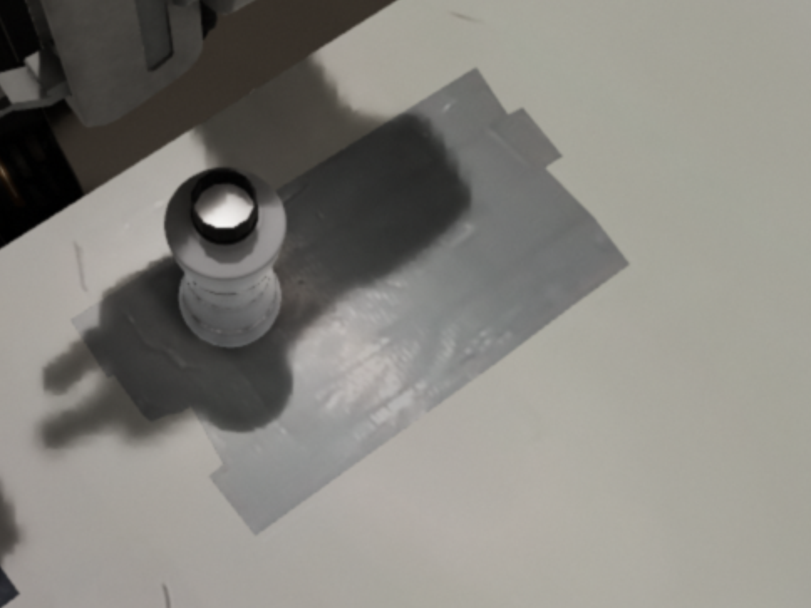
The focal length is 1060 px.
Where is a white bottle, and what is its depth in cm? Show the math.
Location: (223, 258)
Endpoints: (174, 257), (278, 257)
Apparent size = 278 − 174 = 104 px
Actual size ≈ 5.5 cm
Distance from the camera = focal length × actual size ÷ apparent size = 1060 × 5.5 ÷ 104 = 56.1 cm
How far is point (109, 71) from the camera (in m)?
0.51
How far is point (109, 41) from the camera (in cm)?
48.9
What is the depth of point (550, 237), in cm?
74.6
